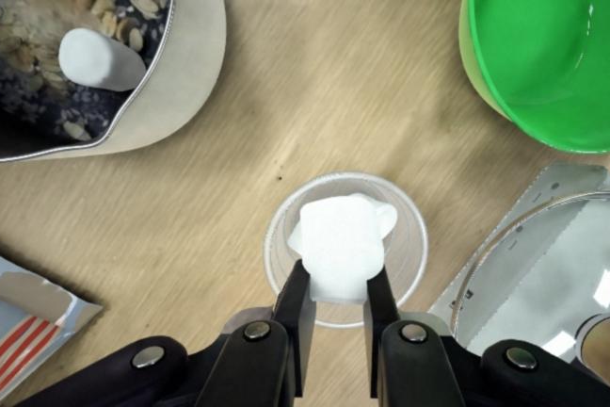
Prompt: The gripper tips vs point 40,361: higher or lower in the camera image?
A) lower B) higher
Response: B

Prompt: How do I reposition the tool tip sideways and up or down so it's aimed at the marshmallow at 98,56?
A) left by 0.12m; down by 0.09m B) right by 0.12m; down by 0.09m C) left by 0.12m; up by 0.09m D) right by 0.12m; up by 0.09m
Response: C

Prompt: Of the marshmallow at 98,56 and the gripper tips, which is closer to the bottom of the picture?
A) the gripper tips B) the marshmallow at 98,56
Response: A

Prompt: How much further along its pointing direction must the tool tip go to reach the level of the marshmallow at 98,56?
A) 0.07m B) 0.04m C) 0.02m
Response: A

